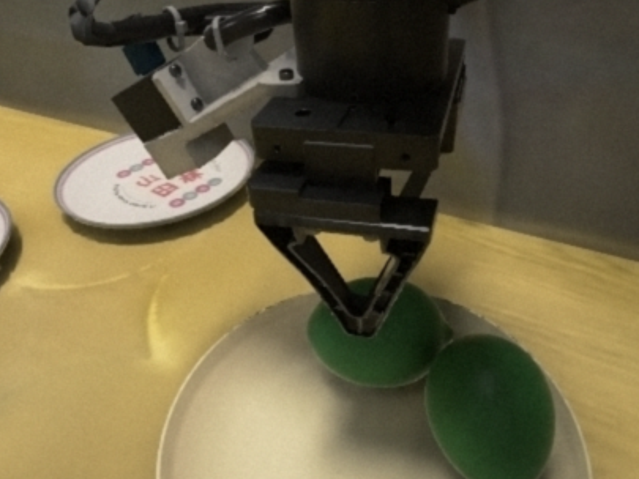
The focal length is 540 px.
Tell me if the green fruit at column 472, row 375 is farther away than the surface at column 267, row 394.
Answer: No
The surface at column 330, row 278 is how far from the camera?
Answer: Approximately 21.8cm
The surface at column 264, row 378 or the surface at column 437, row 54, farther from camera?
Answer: The surface at column 264, row 378
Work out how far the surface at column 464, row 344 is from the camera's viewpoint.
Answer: Approximately 25.7cm
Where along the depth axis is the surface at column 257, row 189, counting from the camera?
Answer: Approximately 18.3cm
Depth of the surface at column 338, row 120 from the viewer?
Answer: Approximately 17.7cm
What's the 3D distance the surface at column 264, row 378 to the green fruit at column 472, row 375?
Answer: Approximately 12.3cm
